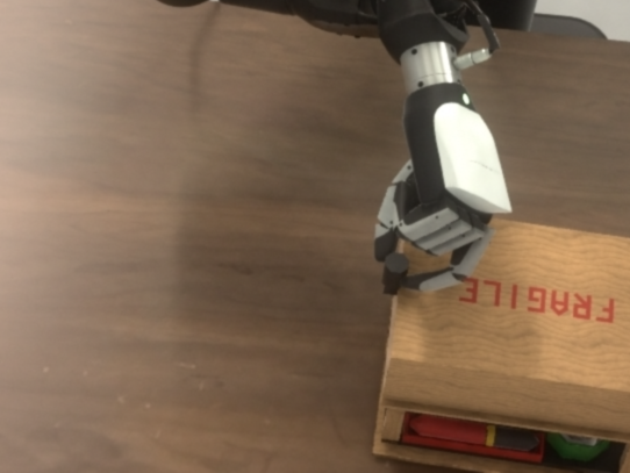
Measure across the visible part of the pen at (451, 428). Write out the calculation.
Real size ≈ 6.7 cm
Edges: (410, 423), (486, 434)
Apparent size = √((486 - 410)² + (434 - 423)²) = 77 px
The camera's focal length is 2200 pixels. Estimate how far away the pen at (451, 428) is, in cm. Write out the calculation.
Depth = focal length × real size / apparent size = 2200 × 6.7 / 77 = 191.4 cm
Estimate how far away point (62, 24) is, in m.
2.16
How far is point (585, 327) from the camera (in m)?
1.83
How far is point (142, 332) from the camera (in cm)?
196.8
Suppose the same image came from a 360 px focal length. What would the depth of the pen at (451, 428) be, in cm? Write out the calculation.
Depth = focal length × real size / apparent size = 360 × 6.7 / 77 = 31.3 cm
